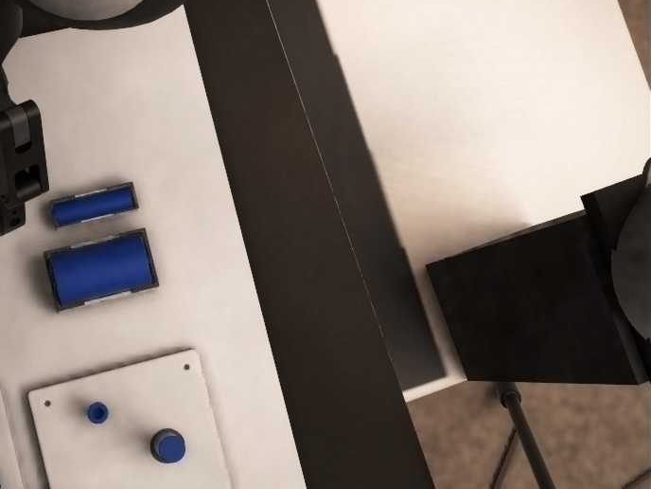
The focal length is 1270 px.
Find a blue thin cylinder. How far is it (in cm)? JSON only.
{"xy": [93, 207], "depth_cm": 81.0}
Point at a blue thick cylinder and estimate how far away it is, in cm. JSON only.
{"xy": [116, 269], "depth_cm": 78.9}
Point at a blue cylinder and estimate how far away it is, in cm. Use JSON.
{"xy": [165, 442], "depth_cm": 76.6}
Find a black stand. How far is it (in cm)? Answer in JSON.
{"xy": [531, 449], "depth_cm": 153.1}
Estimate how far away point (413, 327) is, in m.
1.445
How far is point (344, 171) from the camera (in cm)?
145.4
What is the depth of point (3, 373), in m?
0.803
